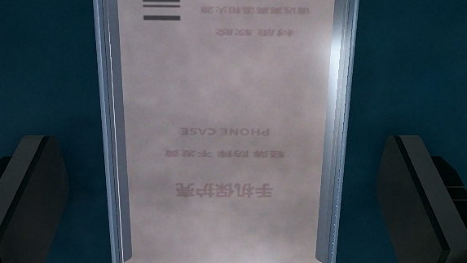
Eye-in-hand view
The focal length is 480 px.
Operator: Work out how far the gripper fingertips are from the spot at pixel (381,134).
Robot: ~4.9 centimetres
